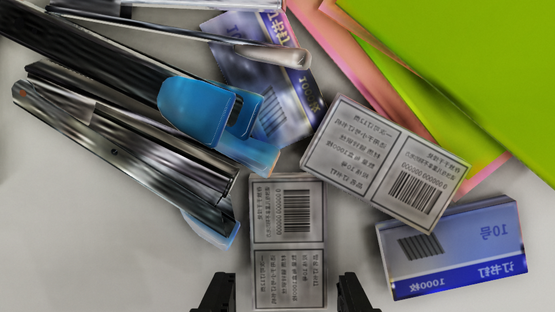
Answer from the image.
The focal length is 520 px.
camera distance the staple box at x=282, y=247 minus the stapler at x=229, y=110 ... 0.04 m
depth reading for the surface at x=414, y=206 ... 0.18 m
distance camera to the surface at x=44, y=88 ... 0.18 m
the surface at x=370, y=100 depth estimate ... 0.19 m
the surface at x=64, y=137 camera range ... 0.20 m
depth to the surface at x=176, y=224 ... 0.20 m
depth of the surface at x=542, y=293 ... 0.21 m
